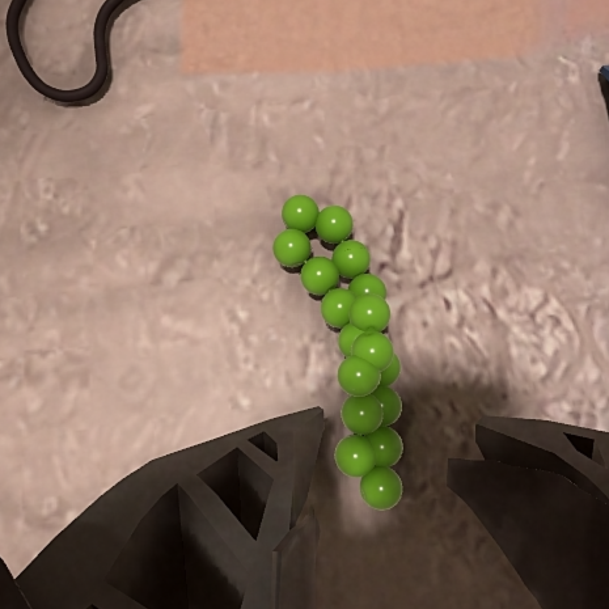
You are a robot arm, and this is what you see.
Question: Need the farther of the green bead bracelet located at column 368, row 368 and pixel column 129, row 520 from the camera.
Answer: The green bead bracelet located at column 368, row 368 is farther.

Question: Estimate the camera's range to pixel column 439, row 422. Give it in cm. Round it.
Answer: I'd estimate 13 cm.

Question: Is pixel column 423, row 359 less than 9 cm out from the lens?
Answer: no

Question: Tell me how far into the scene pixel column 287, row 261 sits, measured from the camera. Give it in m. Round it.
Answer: Around 0.14 m.

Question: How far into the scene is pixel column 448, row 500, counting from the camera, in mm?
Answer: Roughly 129 mm from the viewpoint.

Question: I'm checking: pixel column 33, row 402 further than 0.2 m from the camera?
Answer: no

